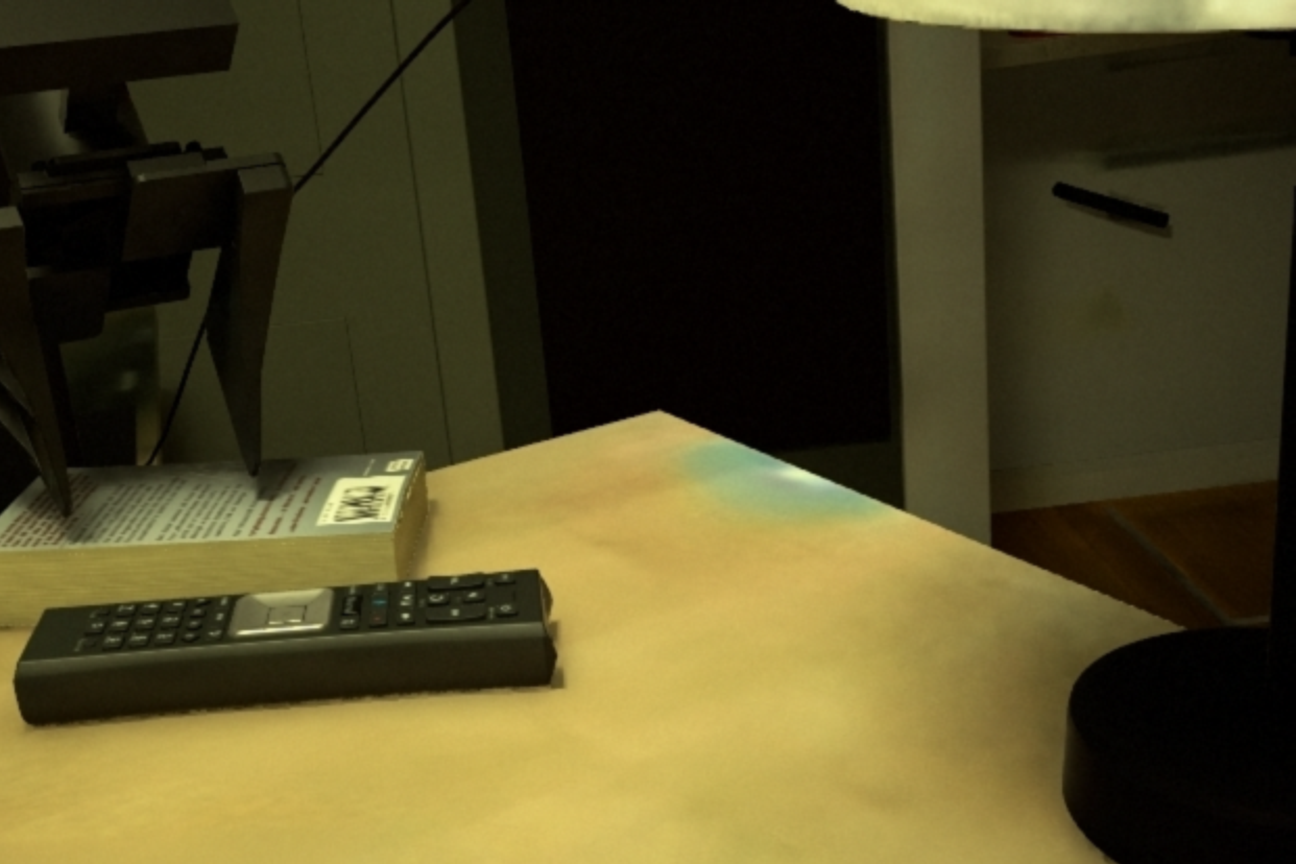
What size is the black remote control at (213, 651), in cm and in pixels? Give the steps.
Physical size: about 18.5 cm
Opposite edges: (17, 667), (548, 626)
Size in the image = sqrt((548 - 17)^2 + (667 - 626)^2) = 533 px
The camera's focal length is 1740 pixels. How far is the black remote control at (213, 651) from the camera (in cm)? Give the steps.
Distance = focal length * physical size / size in the image = 1740 * 18.5 / 533 = 60.4 cm
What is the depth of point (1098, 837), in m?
0.486
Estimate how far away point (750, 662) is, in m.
0.614
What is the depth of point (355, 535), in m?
0.670
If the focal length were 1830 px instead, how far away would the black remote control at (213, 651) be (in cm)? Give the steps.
Distance = focal length * physical size / size in the image = 1830 * 18.5 / 533 = 63.5 cm
